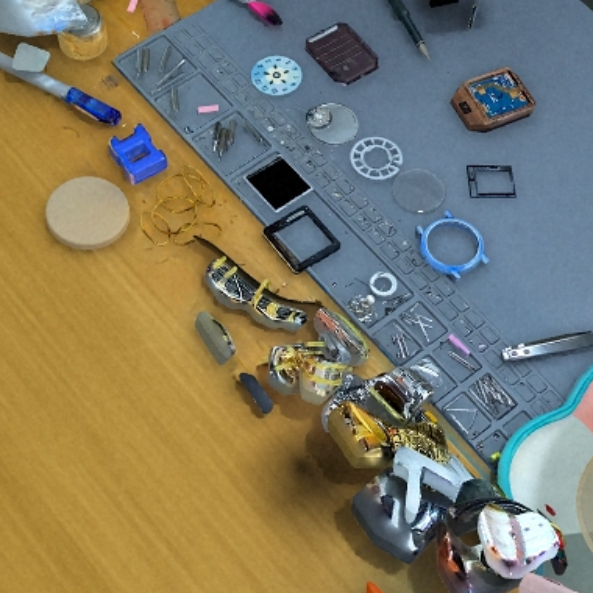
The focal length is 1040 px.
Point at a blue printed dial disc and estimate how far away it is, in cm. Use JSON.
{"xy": [273, 71], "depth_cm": 74.9}
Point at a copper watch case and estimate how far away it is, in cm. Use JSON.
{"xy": [497, 103], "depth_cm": 73.7}
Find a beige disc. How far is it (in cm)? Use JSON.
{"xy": [86, 205], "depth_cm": 69.6}
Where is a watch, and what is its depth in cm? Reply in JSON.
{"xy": [406, 493], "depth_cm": 59.1}
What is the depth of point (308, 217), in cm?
70.4
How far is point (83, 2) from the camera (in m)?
0.757
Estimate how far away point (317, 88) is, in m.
0.748
